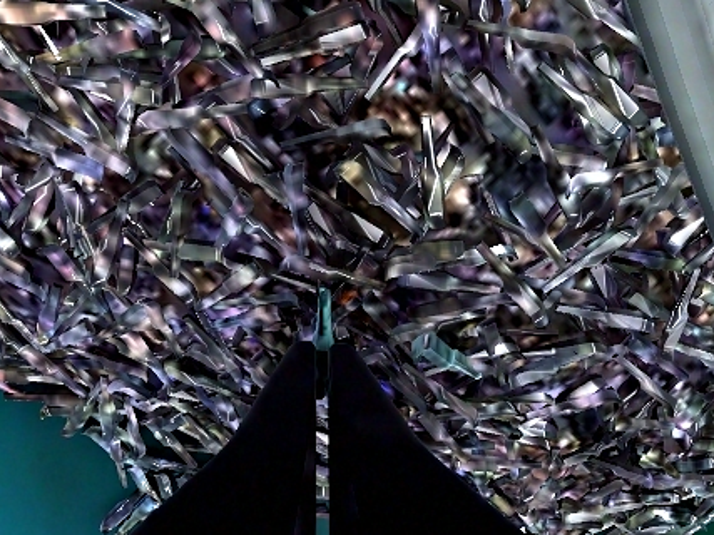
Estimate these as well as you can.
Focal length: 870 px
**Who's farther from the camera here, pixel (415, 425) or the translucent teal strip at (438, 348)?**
Pixel (415, 425).

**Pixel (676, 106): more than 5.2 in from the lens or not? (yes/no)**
No.

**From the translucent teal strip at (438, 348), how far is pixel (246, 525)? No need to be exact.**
2 in.

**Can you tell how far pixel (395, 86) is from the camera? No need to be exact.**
4 in.

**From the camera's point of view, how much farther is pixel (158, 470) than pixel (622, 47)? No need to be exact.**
2 in.

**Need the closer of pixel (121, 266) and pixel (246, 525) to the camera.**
Pixel (246, 525).

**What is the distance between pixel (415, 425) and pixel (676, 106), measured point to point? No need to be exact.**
3 in.

